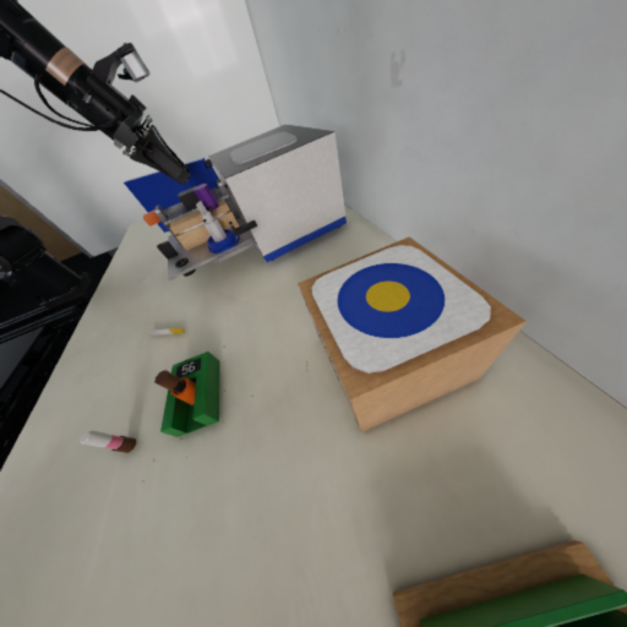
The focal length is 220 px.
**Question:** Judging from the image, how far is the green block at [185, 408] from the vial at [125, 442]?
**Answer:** ~0.077 m

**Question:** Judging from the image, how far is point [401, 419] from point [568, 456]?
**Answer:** ~0.131 m

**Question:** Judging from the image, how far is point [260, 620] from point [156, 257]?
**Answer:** ~0.737 m

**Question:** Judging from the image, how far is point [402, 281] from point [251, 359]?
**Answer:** ~0.233 m

